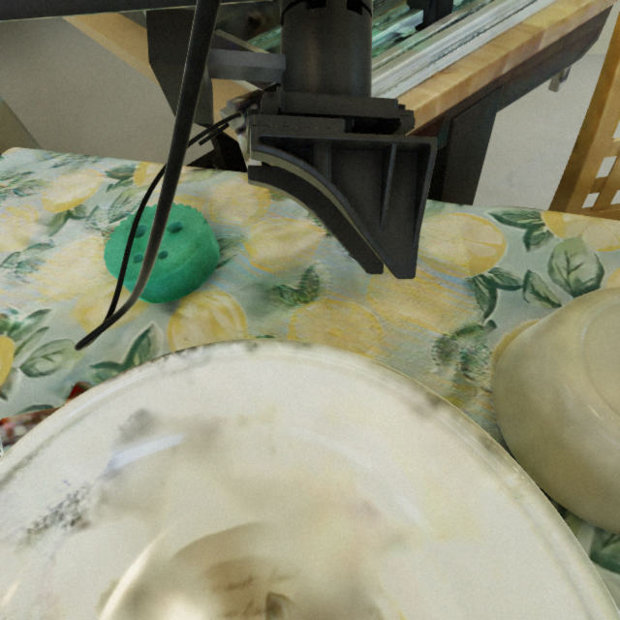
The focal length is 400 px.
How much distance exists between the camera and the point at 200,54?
8.2 centimetres

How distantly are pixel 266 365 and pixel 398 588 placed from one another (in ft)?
0.454

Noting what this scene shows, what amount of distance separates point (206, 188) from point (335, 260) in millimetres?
186

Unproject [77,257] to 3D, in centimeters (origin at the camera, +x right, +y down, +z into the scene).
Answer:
(-24.0, -5.5, 41.0)

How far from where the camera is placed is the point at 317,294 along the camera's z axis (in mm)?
340

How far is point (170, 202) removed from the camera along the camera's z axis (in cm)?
11.8

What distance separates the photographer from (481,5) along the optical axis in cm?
51.0

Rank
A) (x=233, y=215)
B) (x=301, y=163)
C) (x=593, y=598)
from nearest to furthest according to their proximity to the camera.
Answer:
1. (x=593, y=598)
2. (x=301, y=163)
3. (x=233, y=215)

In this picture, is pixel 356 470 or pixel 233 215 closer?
pixel 356 470

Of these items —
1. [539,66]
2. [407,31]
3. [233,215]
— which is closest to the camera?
[233,215]

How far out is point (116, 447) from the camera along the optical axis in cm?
24.6

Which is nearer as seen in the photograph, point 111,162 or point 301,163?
point 301,163

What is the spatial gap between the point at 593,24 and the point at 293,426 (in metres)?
0.806

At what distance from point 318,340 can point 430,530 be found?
0.150 meters

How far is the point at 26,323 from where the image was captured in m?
0.369

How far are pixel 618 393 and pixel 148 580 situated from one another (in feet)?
0.898

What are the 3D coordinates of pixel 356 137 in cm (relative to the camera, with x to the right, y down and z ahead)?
(2.5, -9.0, 20.7)

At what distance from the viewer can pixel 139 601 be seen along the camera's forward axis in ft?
0.736

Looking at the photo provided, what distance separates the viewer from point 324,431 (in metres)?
0.244

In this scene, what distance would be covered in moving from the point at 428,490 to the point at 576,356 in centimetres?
10.6

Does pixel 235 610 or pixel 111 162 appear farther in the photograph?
pixel 111 162

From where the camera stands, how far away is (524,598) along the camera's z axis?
6.90 inches

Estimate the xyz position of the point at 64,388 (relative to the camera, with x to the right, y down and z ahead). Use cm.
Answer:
(-20.0, 6.4, 32.3)
